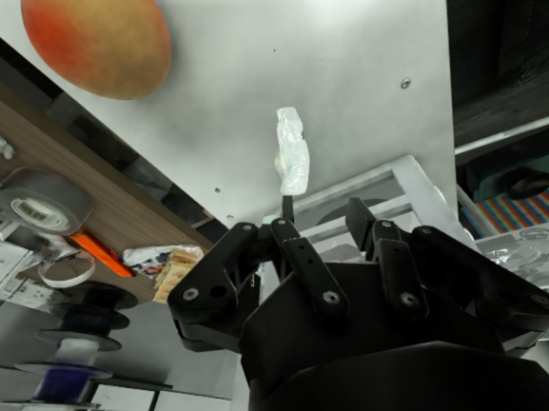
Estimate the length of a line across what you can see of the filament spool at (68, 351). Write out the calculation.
True size ≈ 8.5 cm
Endpoints: (67, 364), (70, 330)
Size in the image = √((70 − 67)² + (364 − 330)²) = 34 px
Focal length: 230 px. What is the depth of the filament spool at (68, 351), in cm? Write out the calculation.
Distance from the camera = focal length × true size ÷ size in the image = 230 × 8.5 ÷ 34 = 57.5 cm
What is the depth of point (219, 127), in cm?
22.9
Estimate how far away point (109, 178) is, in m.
0.377
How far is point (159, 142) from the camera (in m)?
0.241
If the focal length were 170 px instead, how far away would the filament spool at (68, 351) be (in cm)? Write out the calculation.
Distance from the camera = focal length × true size ÷ size in the image = 170 × 8.5 ÷ 34 = 42.5 cm
